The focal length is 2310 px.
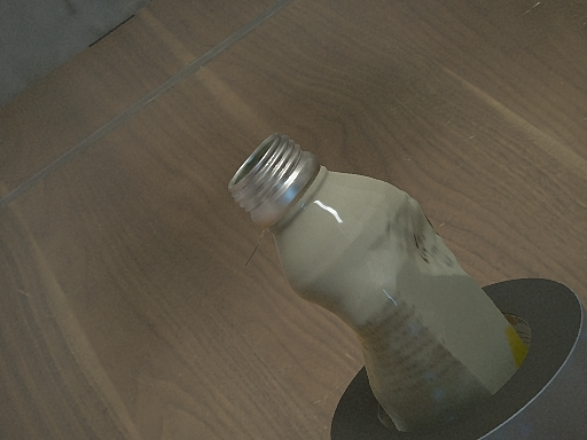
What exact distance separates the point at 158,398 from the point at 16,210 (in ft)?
1.440

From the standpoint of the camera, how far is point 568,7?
142.6cm

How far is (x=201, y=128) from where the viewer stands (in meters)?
1.618

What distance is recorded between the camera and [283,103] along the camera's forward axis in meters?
1.567

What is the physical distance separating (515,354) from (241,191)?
0.140 meters

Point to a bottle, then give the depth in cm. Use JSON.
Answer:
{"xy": [409, 316], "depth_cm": 96.8}

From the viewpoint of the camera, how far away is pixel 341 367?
119.7cm

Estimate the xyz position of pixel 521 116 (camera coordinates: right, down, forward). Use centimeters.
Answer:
(13.1, -6.0, 133.0)

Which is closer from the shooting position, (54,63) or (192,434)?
(192,434)

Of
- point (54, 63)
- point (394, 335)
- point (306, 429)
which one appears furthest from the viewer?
point (54, 63)

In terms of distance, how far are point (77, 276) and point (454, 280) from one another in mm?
567

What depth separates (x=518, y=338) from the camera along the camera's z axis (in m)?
1.008

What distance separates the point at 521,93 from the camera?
1.357m

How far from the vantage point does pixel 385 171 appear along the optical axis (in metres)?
1.374

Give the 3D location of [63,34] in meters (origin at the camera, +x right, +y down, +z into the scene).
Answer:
(-0.193, -0.155, 1.940)

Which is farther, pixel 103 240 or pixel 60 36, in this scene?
pixel 60 36

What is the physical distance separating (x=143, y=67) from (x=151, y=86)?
0.183 ft

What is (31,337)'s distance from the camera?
1.473 metres
